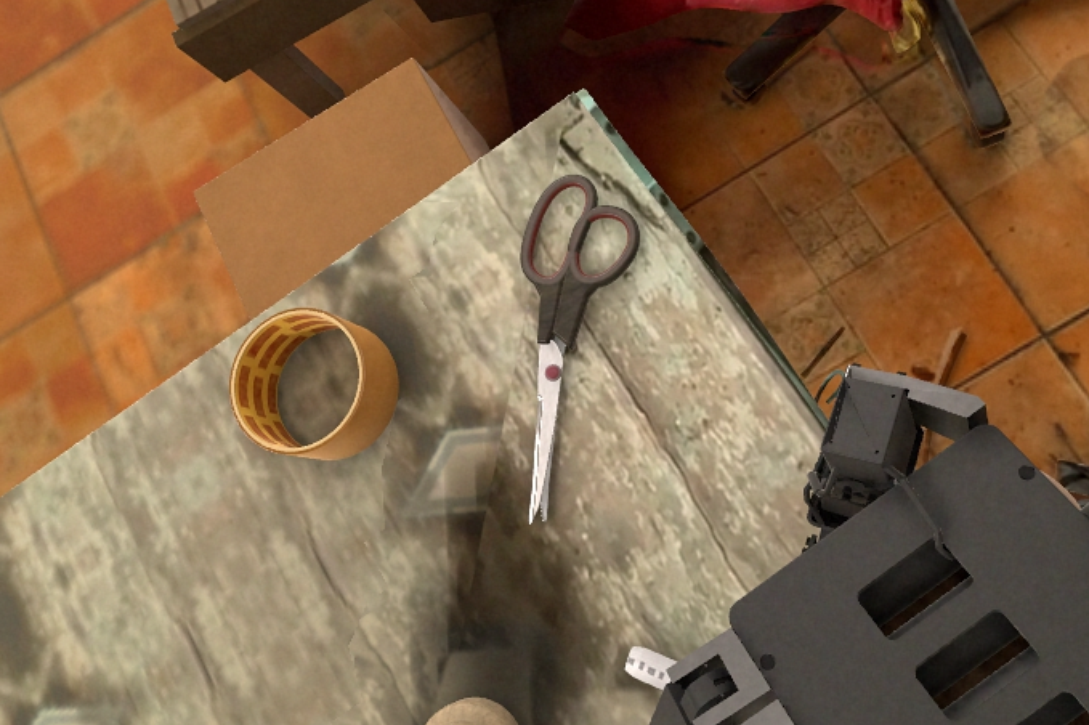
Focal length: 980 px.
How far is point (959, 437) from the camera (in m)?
0.362
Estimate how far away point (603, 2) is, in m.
1.281
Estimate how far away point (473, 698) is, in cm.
53.2
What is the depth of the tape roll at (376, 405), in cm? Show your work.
Actual span ~ 9.3 cm
Edge pixels: (234, 360), (392, 412)
Span in the image = sqrt((392 - 234)**2 + (412 - 360)**2) = 166 px
Distance = focal length * actual span / span in the image = 980 * 9.3 / 166 = 54.9 cm
